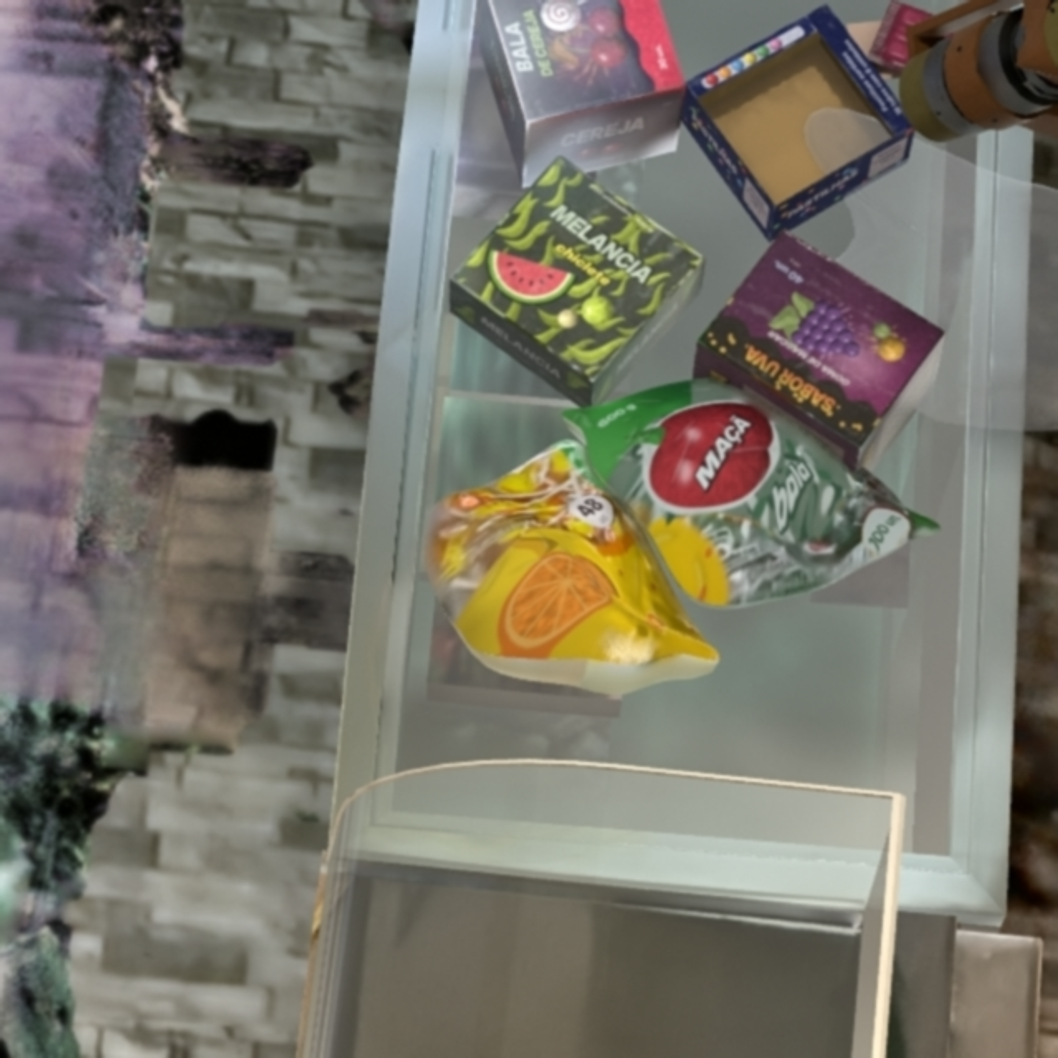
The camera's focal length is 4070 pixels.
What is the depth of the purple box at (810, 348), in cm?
300.1
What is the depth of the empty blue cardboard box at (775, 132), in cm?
291.6
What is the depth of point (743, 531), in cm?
277.8
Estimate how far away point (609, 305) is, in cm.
285.3
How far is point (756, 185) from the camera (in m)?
2.892
